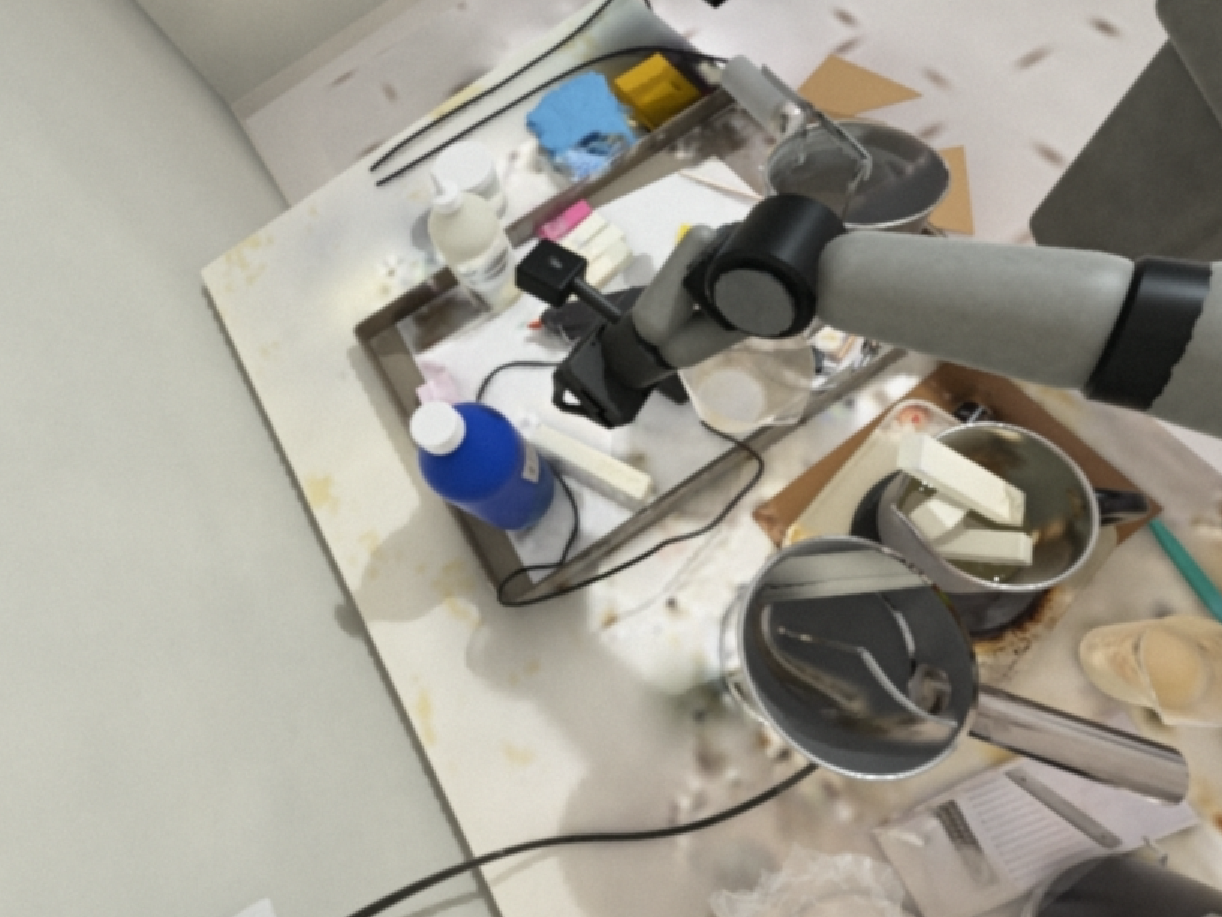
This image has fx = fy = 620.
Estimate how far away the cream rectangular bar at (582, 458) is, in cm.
68.0
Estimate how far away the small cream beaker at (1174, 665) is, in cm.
44.5
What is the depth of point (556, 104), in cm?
86.0
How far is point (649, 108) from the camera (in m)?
0.815
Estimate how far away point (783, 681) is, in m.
0.463
